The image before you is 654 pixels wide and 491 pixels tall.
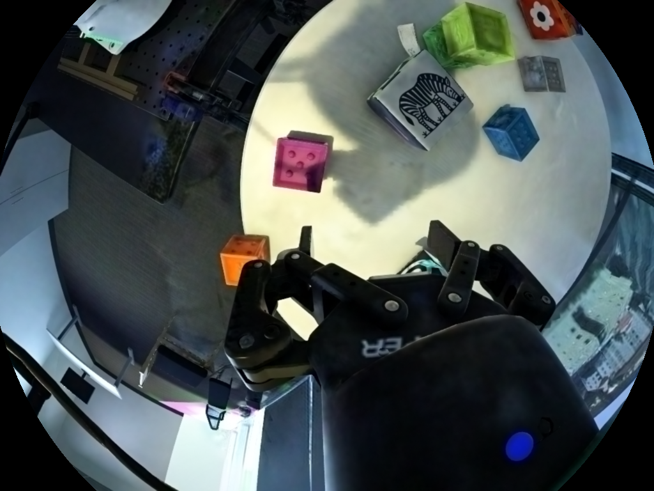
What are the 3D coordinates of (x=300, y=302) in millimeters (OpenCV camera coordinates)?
(-14, 30, 119)

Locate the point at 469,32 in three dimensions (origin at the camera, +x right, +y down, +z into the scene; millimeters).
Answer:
(135, -201, 123)

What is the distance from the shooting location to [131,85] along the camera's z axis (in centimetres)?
20.7

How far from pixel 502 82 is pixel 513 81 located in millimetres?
25

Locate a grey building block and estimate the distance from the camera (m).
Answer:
[533,83], 0.187 m

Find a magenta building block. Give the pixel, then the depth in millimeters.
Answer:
[302,169], 242 millimeters

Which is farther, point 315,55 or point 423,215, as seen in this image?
point 423,215

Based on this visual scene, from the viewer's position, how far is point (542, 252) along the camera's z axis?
1.176 ft

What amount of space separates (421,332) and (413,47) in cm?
26.8

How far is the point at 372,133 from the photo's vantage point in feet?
0.878

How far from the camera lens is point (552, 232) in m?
0.334

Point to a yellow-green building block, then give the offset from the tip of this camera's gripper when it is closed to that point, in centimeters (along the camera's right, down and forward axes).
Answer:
(485, 43), offset (11.6, -17.6, -5.2)

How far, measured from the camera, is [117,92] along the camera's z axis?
0.675ft

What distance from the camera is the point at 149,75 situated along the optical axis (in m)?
0.222

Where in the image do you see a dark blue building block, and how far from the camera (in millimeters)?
(511, 137), 212 millimeters

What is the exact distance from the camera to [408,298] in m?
0.088

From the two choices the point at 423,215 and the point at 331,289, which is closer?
the point at 331,289

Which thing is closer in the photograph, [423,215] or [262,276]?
[262,276]

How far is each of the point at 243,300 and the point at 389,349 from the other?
0.192 ft

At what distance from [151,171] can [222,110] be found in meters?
0.166

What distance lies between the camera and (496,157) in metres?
0.273
